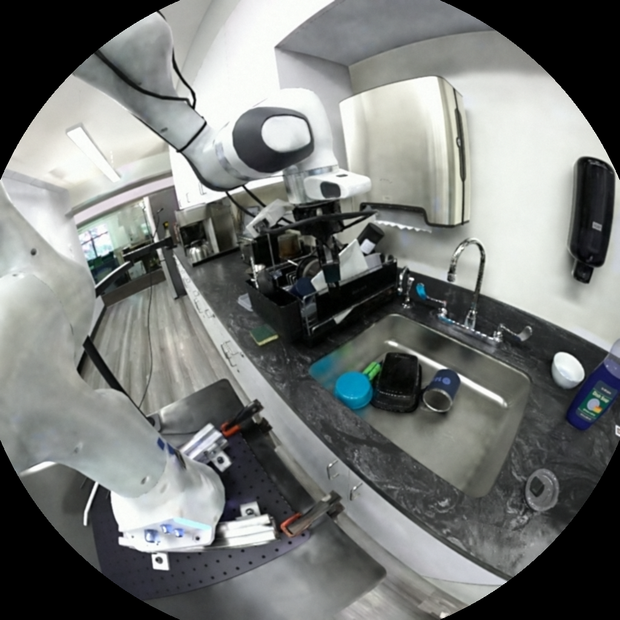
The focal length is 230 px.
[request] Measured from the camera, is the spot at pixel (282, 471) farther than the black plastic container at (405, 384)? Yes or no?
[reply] No.
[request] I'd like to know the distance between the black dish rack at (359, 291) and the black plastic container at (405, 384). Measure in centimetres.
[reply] 30.8 cm.
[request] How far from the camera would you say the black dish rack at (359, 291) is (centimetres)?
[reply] 68.2 cm.
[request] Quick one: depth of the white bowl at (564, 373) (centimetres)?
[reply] 34.8 cm.
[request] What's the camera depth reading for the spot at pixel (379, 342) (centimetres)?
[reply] 81.8 cm.
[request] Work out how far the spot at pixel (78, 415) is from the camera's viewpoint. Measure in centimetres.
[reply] 9.3 cm.
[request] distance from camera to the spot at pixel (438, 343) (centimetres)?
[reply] 66.7 cm.
